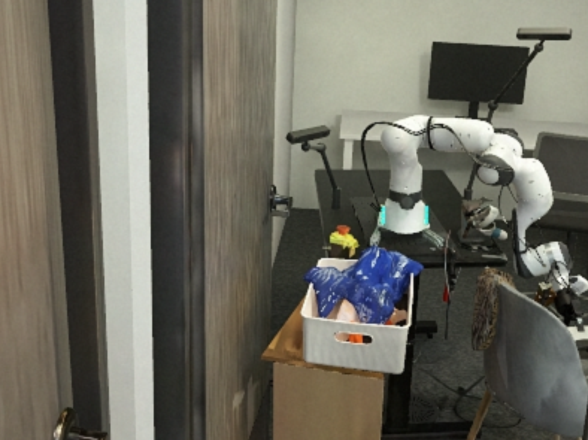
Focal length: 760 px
Query: Find the distance between the animal print cloth at x=482, y=319 and the camera. Tell me briefly.
Result: Approximately 2.29 m.
Query: Tell me the distance from the camera to the blue bandana at x=370, y=282. Answer in a sentence.
Result: It's about 2.18 m away.
Query: Who's closer to the camera, the surface at x=66, y=315 or the surface at x=560, y=249? Tell me briefly.
Result: the surface at x=66, y=315
Query: What is the depth separation between the surface at x=26, y=385 and the surface at x=575, y=421, the farther of the two? Answer in a sentence.
Result: It's 1.08 m farther away.
